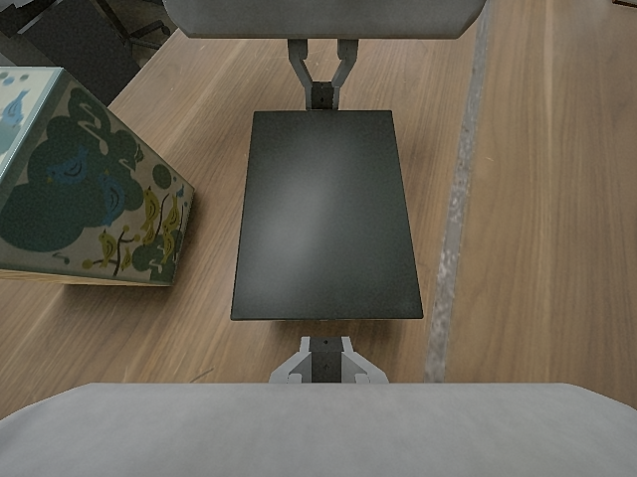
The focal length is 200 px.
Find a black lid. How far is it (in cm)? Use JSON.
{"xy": [335, 192], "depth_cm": 14.3}
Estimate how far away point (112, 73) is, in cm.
44.7
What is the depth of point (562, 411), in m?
0.06
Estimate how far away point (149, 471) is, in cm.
4.9
